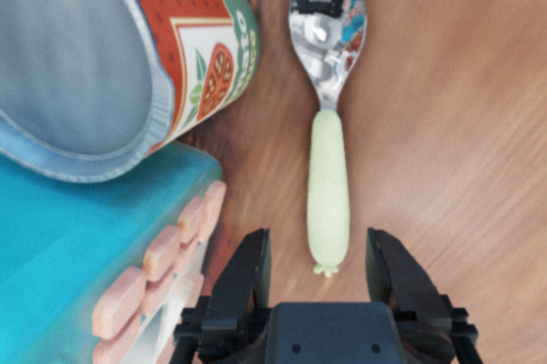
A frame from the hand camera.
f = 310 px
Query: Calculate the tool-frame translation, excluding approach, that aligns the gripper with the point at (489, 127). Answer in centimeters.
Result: Shift 7.9 centimeters to the right and 5.0 centimeters up.
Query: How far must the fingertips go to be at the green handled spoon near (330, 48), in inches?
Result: I estimate 3.5 inches.
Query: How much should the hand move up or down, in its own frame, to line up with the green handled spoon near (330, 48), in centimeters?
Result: You'd move 8.4 centimeters up.
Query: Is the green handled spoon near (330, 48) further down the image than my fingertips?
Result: No.
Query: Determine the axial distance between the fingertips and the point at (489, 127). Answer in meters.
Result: 0.025 meters.
